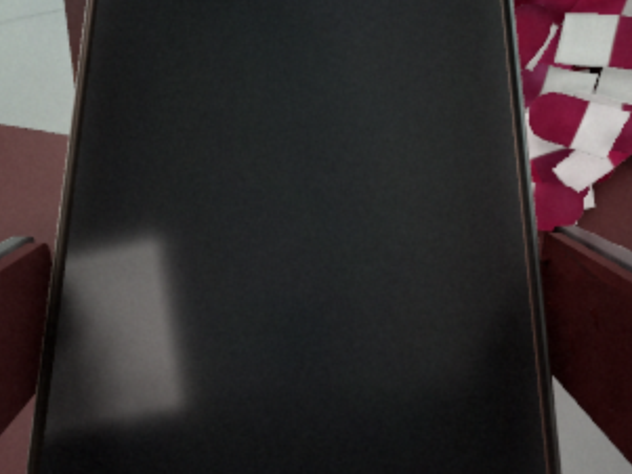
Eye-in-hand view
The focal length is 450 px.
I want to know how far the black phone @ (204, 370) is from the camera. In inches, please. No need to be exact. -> 3
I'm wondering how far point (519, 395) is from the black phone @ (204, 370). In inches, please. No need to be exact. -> 2
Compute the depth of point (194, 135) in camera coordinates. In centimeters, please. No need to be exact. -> 8
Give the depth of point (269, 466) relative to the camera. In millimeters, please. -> 67
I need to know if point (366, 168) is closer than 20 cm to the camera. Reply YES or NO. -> YES.
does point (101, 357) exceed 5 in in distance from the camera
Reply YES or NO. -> NO.
